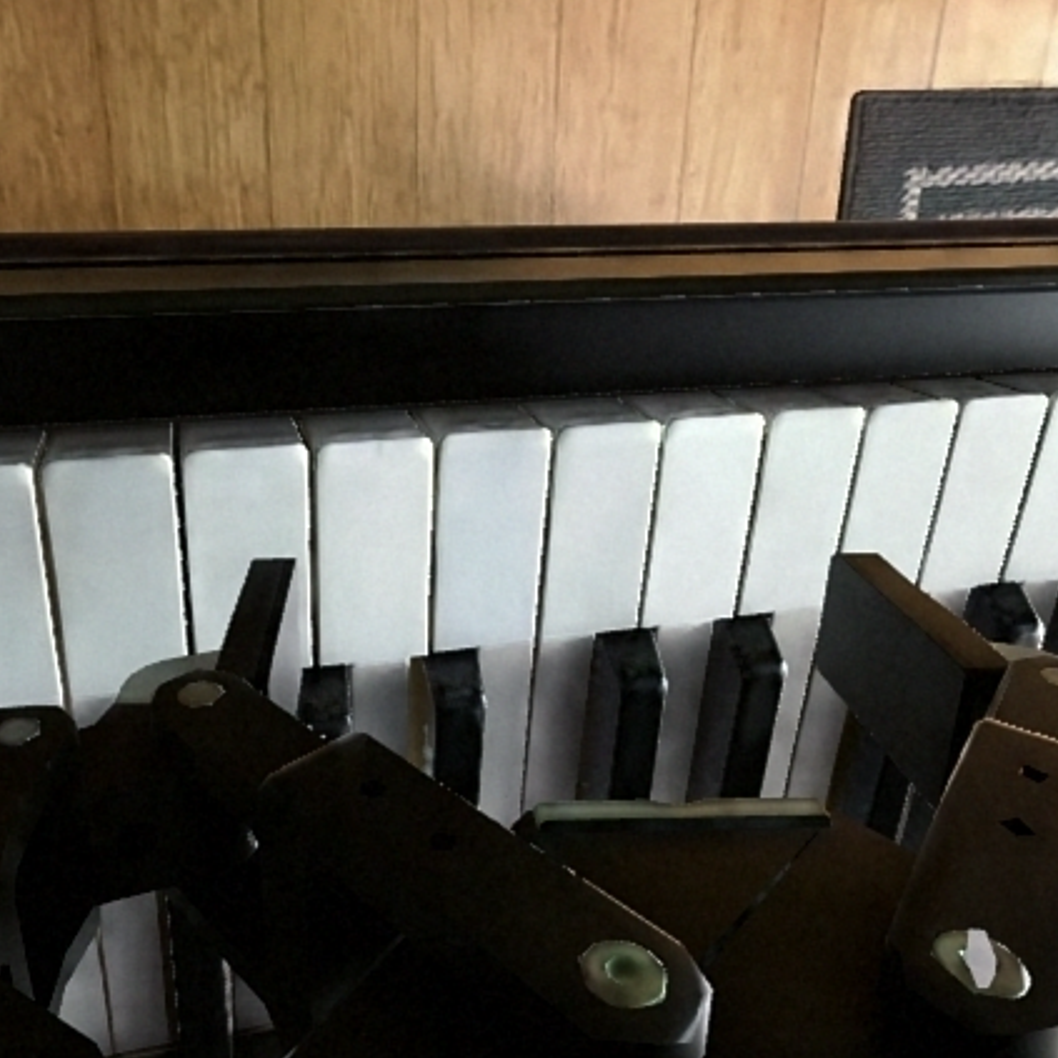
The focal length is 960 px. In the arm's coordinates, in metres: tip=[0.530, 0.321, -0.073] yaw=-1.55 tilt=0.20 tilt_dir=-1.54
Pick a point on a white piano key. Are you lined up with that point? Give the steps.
White piano key: at (986, 491)
Going straight down, the gripper lands at: (504, 522)
Offset right in the picture ~ 0.117 m
Offset up in the picture ~ -0.003 m
Picture right, in the arm's axes = (cos(yaw), sin(yaw)) = (cos(-1.55), sin(-1.55)) = (0.021, -1.000)
Picture up, in the arm's axes = (-sin(yaw), cos(yaw)) = (1.000, 0.021)
Move = offset right * picture right + offset up * picture up = 0.117 * (0.021, -1.000) + (-0.003) * (1.000, 0.021) = (-0.001, -0.117) m
Target = tip + move = (0.530, 0.321) + (-0.001, -0.117) = (0.529, 0.204) m
Length of the move = sqrt((-0.001)**2 + (-0.117)**2) = 0.117 m
Lined up (within 0.02 m)? 0.117 >= 0.02, so no
